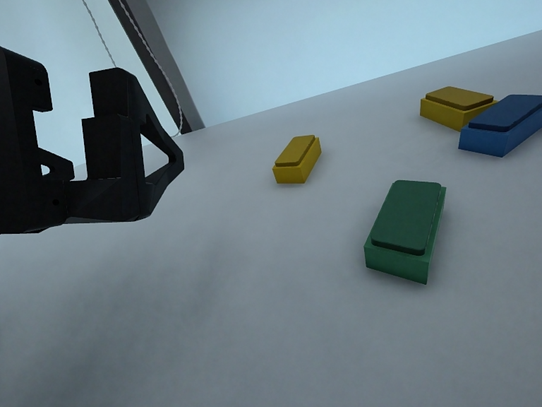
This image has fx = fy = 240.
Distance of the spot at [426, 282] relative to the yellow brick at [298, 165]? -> 14.3 cm
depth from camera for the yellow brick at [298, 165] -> 23.4 cm
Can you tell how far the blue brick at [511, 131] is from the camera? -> 17.7 cm
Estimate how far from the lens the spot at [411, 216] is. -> 13.7 cm
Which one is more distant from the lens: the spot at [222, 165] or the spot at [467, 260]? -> the spot at [222, 165]
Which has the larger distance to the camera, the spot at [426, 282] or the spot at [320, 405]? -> the spot at [426, 282]
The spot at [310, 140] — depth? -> 26.0 cm
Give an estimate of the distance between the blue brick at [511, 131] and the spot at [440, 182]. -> 6.0 cm
